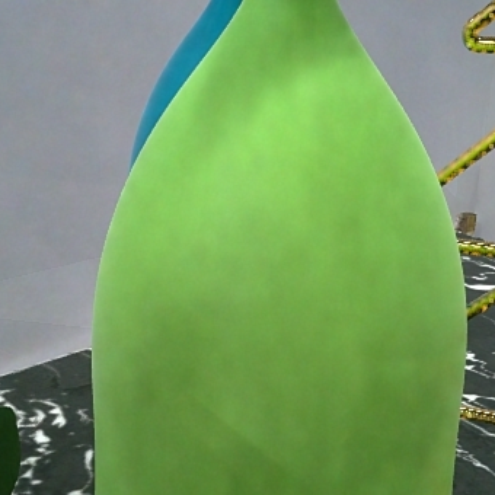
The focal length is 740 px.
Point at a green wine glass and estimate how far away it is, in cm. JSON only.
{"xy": [313, 259], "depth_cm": 12.0}
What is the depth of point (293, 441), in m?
0.125
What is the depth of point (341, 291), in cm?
12.1
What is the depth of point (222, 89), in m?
0.126
